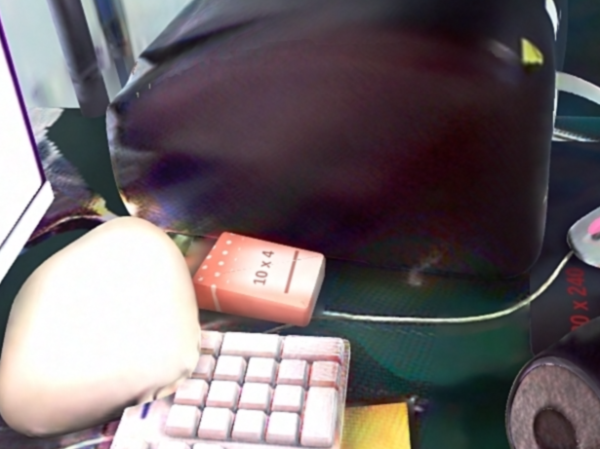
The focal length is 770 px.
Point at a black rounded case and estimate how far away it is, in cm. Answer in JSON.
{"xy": [396, 136], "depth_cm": 45.2}
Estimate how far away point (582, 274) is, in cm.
50.2
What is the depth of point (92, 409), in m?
0.430
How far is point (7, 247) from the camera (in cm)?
45.9
